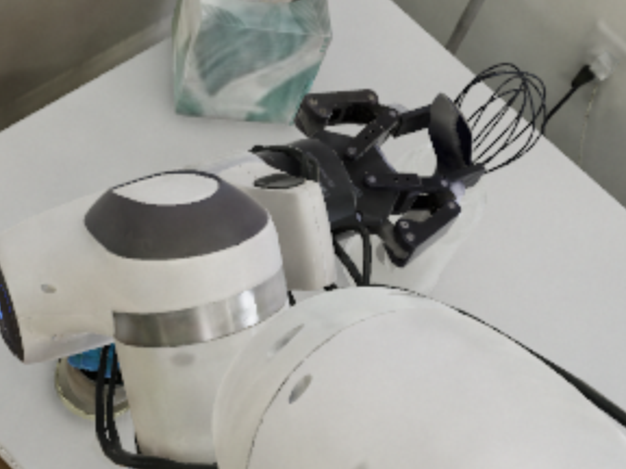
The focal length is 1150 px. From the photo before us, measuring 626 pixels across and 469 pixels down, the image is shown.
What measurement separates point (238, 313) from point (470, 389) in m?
0.281

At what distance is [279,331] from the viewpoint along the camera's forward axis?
1.295 ft

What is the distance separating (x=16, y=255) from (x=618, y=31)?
108.5 cm

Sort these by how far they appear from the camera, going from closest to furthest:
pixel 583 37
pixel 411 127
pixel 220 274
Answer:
pixel 220 274, pixel 411 127, pixel 583 37

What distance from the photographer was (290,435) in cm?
34.7

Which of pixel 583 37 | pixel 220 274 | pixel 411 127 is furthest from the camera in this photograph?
pixel 583 37

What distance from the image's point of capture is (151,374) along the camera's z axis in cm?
59.5

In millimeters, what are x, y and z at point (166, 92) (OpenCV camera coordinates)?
(-135, -132, 1064)

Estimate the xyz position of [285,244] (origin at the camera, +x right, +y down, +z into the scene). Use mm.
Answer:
(-16, 6, 677)

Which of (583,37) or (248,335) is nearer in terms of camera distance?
(248,335)

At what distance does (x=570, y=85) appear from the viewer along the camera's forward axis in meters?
1.616

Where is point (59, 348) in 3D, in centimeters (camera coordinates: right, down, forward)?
(-13.9, 6.3, 64.7)

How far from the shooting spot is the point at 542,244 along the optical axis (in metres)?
1.090

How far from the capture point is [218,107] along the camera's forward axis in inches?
41.26

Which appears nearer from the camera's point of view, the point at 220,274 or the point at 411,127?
the point at 220,274

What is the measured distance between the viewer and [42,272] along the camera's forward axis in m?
0.620

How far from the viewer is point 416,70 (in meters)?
1.165

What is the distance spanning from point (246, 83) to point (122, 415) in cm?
31.4

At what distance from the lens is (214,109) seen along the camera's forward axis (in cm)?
105.0

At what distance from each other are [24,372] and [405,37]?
0.531 metres

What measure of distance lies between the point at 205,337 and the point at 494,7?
116.4cm

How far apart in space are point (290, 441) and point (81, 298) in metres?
0.286
